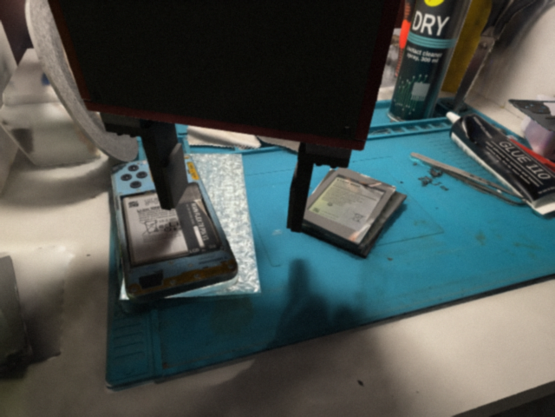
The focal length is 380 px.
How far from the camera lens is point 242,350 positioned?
22.5 cm

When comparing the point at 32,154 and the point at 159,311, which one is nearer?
the point at 159,311

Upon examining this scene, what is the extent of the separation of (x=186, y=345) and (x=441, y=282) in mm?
182

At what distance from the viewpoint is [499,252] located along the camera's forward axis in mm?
304

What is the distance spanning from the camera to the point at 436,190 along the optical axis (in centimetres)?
36.6

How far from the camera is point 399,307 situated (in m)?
0.257

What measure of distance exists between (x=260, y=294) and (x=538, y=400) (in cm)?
66.7

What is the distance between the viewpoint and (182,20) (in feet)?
0.533

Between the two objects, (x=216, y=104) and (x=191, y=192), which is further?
(x=191, y=192)

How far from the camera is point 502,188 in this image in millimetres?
356

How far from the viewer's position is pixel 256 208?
330mm

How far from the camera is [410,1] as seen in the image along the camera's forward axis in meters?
0.428

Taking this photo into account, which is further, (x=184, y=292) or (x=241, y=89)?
(x=184, y=292)

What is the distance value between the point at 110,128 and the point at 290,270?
15.1 centimetres

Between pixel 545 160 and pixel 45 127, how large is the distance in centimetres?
48.7

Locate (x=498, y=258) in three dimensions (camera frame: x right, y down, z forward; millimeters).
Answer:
(172, 39, 299)

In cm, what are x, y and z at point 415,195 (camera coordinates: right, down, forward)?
(12.9, -1.2, 35.7)

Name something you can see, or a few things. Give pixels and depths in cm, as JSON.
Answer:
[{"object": "spray can", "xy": [432, 38], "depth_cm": 40.8}, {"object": "black glue tube", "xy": [541, 180], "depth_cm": 35.8}, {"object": "phone battery", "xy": [342, 218], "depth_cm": 30.5}]
